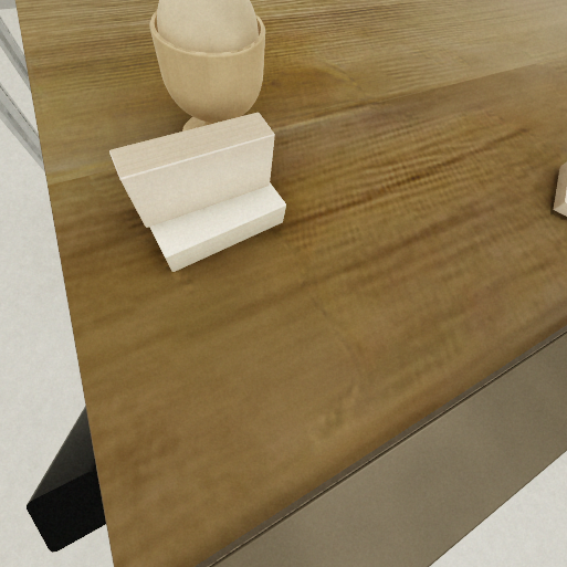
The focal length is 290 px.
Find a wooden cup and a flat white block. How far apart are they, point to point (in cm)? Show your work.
Wooden cup: pixel (199, 95), depth ≈ 12.5 cm
Flat white block: pixel (229, 219), depth ≈ 13.0 cm
Difference across the image ≈ 5.4 cm
Depth difference = 13.0 - 12.5 = 0.5 cm
Total distance = sqrt(difference across the image^2 + depth difference^2) = sqrt(5.4^2 + 0.5^2) = 5.4 cm
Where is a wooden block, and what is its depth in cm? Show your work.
Location: (214, 178)
Edge pixels: (126, 189), (274, 140)
Span in pixels = sqrt((274 - 126)^2 + (189 - 140)^2) = 156 px
Actual span ≈ 5.9 cm
Depth = focal length * actual span / span in pixels = 290 * 5.9 / 156 = 11.0 cm
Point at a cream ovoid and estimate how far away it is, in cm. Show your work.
Location: (216, 6)
Edge pixels: (158, 8), (253, 8)
Span in pixels = 253 - 158 = 95 px
Actual span ≈ 3.7 cm
Depth = focal length * actual span / span in pixels = 290 * 3.7 / 95 = 11.3 cm
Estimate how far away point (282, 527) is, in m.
0.089
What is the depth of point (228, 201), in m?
0.135
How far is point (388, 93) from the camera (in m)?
0.214
